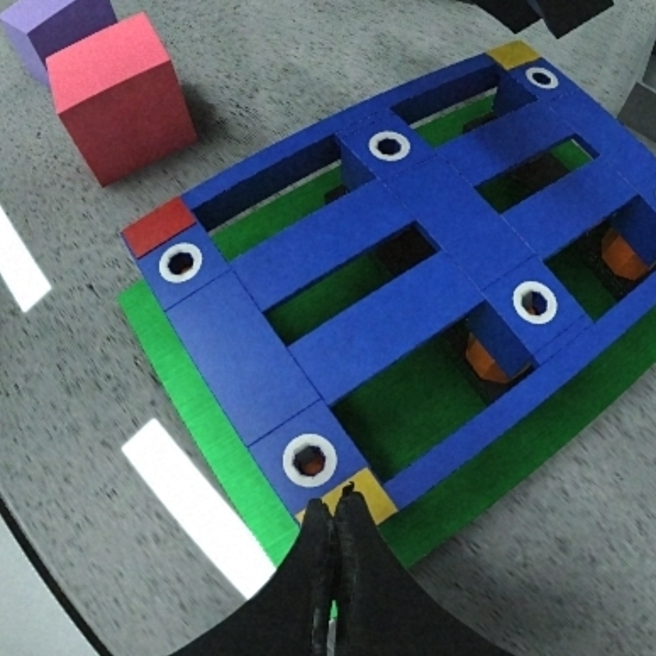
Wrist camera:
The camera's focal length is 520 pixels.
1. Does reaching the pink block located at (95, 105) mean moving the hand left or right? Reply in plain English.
To center on the pink block located at (95, 105), the arm must translate left.
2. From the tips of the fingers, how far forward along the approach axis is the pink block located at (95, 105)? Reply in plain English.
The fingertips would draw even with the pink block located at (95, 105) after a forward move of 13.2 centimeters.
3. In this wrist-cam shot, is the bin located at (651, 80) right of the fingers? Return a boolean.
true
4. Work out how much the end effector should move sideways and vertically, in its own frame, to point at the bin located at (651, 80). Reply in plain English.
To center the bin located at (651, 80) on the tool axis, the gripper moves 21.0 centimeters to the right and 16.6 centimeters up.
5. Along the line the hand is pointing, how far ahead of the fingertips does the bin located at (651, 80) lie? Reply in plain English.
The forward offset of the bin located at (651, 80) from the gripper's fingertips along the gripper's axis is 23.3 centimeters.
